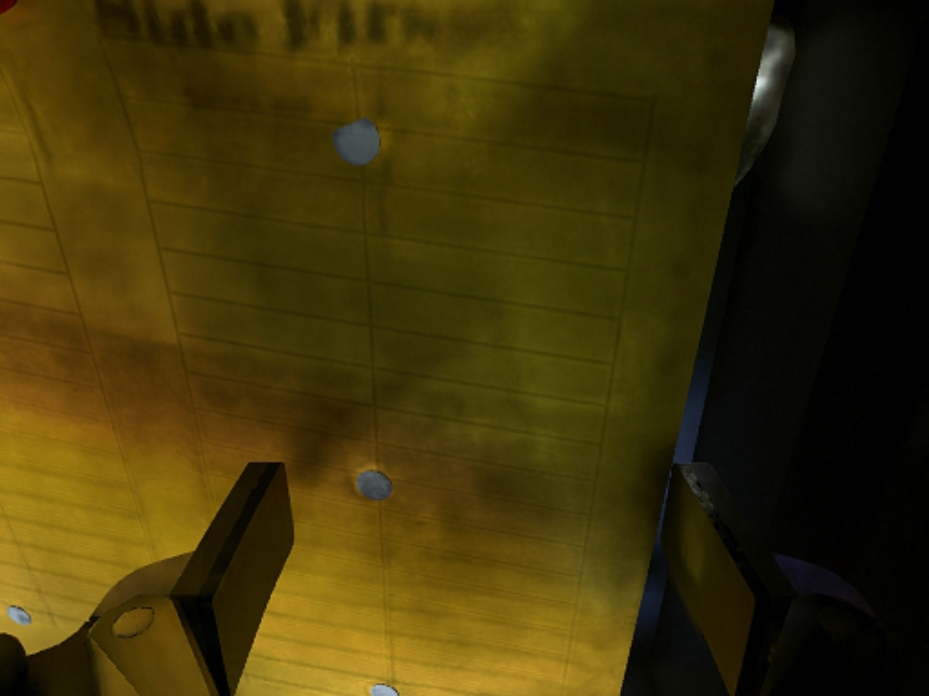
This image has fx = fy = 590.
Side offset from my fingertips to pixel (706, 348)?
9.0 cm right
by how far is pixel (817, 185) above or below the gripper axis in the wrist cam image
5.8 cm up
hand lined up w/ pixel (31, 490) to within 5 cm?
no
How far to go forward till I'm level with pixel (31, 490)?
about 1.7 cm
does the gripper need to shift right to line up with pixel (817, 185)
yes
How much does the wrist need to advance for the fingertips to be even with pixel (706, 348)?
about 9.6 cm
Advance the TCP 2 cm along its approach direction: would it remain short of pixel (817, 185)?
yes
